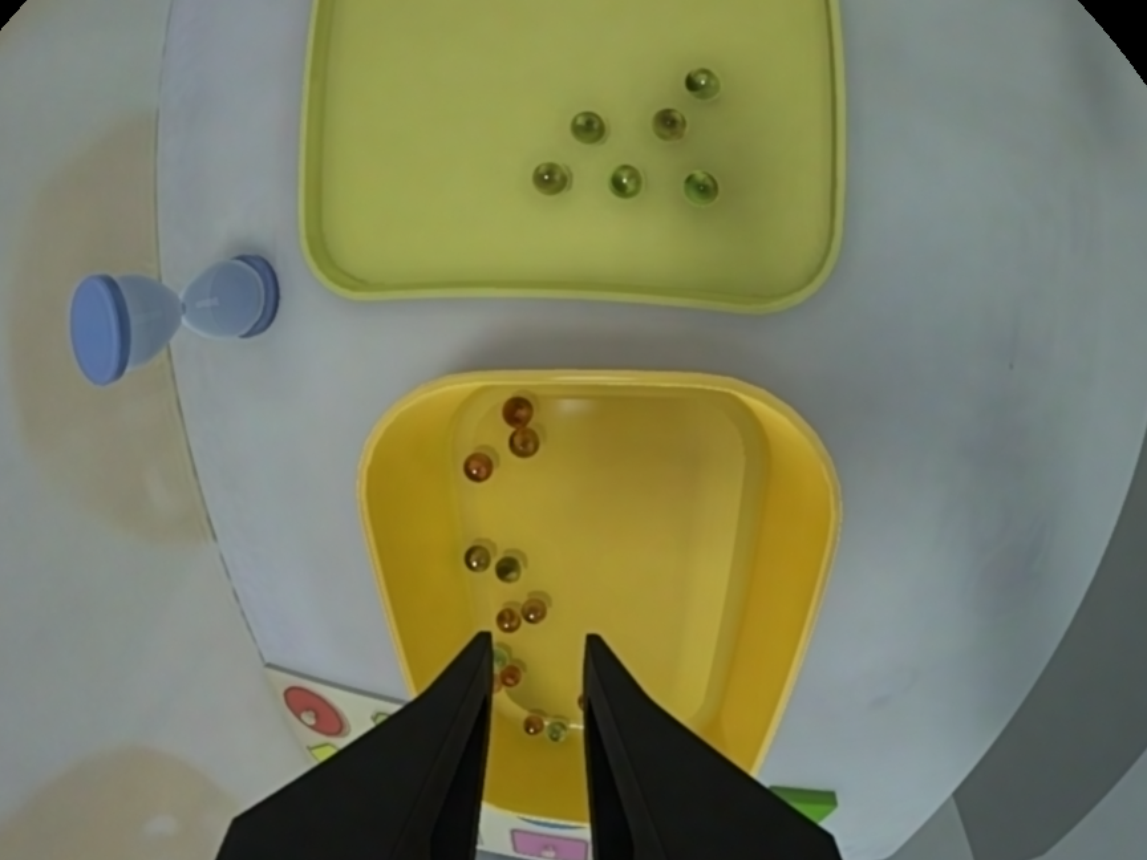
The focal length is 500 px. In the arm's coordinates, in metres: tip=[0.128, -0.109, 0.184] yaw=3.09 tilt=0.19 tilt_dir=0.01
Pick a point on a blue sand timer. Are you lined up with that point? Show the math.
Blue sand timer: at (126, 321)
Where the gripper would land: (591, 475)
Offset right in the picture ~ -0.147 m
Offset up in the picture ~ 0.081 m
Picture right, in the arm's axes = (cos(yaw), sin(yaw)) = (cos(3.09), sin(3.09)) = (-0.999, 0.052)
Picture up, in the arm's axes = (-sin(yaw), cos(yaw)) = (-0.052, -0.999)
Move = offset right * picture right + offset up * picture up = -0.147 * (-0.999, 0.052) + 0.081 * (-0.052, -0.999) = (0.143, -0.089) m
New position = tip + move = (0.128, -0.109) + (0.143, -0.089) = (0.271, -0.198) m
Length of the move = sqrt(0.143**2 + (-0.089)**2) = 0.168 m
Lined up (within 0.02 m)? 0.168 >= 0.02, so no
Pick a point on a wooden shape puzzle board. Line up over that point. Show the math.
Wooden shape puzzle board: at (357, 712)
Where the gripper would land: (591, 475)
Offset right in the picture ~ -0.151 m
Offset up in the picture ~ -0.195 m
Picture right, in the arm's axes = (cos(yaw), sin(yaw)) = (cos(3.09), sin(3.09)) = (-0.999, 0.052)
Picture up, in the arm's axes = (-sin(yaw), cos(yaw)) = (-0.052, -0.999)
Move = offset right * picture right + offset up * picture up = -0.151 * (-0.999, 0.052) + (-0.195) * (-0.052, -0.999) = (0.161, 0.187) m
New position = tip + move = (0.128, -0.109) + (0.161, 0.187) = (0.289, 0.078) m
Length of the move = sqrt(0.161**2 + 0.187**2) = 0.247 m
Lined up before the move (within 0.02 m)? 0.247 >= 0.02, so no
